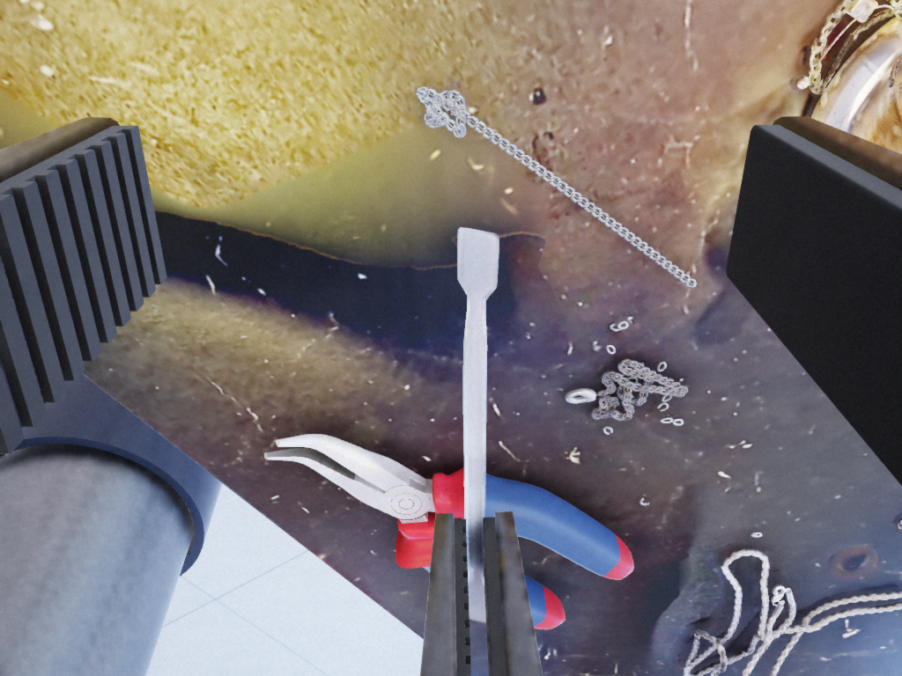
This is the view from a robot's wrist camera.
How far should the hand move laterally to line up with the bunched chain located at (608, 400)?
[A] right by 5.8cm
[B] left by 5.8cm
A
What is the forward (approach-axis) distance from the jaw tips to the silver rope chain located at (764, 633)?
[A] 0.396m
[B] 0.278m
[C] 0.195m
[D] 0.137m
D
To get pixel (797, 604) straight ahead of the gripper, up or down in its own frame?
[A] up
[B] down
B
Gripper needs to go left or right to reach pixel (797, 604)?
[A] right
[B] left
A
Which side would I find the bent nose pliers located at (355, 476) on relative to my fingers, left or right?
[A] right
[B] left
B
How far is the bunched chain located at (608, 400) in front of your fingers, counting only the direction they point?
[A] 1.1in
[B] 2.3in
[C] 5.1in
C
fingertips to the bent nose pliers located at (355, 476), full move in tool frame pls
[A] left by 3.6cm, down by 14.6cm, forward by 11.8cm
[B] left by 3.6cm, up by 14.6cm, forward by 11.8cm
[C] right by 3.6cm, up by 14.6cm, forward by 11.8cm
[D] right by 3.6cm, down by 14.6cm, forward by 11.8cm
A
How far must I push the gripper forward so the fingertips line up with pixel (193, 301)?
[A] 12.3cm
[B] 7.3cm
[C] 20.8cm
A
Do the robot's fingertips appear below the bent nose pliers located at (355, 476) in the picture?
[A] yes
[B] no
B
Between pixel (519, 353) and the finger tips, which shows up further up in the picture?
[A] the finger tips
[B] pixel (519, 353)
A
